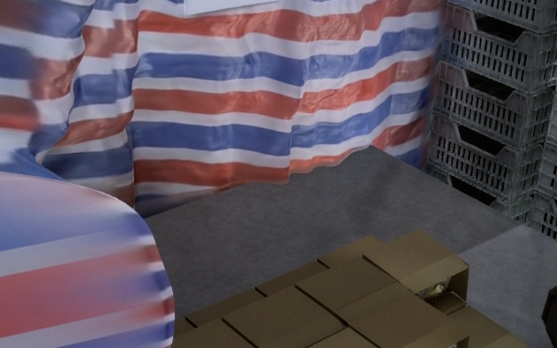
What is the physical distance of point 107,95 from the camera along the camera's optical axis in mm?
2440

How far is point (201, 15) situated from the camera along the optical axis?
2.479m

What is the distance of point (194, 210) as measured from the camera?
2726mm

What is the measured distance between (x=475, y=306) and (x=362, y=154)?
85.0 centimetres

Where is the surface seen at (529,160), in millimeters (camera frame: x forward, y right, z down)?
(3123, 818, -45)

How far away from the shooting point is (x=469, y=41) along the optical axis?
122.89 inches

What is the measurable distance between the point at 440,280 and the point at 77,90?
103.6cm

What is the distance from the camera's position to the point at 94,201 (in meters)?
1.290

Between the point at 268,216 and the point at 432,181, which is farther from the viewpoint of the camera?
the point at 432,181

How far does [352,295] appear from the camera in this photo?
74.32 inches

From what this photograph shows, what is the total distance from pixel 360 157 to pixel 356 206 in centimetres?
31.7

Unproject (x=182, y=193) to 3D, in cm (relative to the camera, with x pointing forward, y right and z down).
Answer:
(283.1, -28.7, 5.9)

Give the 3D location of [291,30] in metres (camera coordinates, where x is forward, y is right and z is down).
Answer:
(2.673, 0.037, -0.402)

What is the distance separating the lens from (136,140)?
269.0 cm

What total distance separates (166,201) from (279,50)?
562mm

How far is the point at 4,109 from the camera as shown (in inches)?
86.22

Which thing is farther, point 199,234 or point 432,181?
point 432,181

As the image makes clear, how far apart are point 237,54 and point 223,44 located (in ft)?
0.148

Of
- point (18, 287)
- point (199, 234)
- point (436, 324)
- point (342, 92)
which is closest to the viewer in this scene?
point (18, 287)

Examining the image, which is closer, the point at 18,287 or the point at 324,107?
the point at 18,287

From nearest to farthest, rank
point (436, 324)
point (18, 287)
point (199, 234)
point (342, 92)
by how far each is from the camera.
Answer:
point (18, 287) → point (436, 324) → point (199, 234) → point (342, 92)

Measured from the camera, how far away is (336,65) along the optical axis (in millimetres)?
2801

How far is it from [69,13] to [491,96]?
1.481 metres
